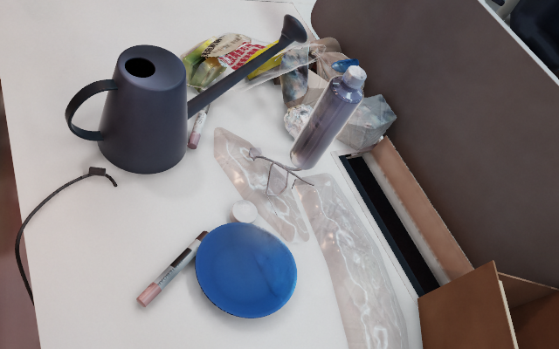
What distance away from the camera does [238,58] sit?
743 millimetres

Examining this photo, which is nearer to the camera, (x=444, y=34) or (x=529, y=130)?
(x=529, y=130)

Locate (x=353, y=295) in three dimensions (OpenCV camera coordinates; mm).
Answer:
(119, 195, 639)

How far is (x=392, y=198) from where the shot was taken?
2.686ft

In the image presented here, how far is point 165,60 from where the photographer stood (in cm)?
57.2

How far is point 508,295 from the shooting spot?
0.636m

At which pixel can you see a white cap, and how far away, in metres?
(249,216), 0.646 metres

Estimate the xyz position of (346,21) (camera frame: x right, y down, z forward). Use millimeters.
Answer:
(155, -356, 920)

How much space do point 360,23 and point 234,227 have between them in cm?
55.2

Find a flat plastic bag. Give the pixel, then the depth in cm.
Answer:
[370, 300], 63.9 cm

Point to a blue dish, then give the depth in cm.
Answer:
[241,270], 60.8 cm

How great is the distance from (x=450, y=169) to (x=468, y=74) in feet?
0.575

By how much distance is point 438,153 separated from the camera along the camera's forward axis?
764mm

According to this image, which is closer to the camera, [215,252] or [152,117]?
[152,117]

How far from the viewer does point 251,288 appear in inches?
23.53

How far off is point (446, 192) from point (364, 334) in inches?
12.77

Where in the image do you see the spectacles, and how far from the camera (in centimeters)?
[280, 183], 68.0 centimeters

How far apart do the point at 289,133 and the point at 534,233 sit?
46.0 cm

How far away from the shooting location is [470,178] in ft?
2.342

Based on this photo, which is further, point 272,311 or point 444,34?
point 444,34

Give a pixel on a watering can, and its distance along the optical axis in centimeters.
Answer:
(151,121), 57.0 centimeters

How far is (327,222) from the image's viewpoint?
2.298 ft
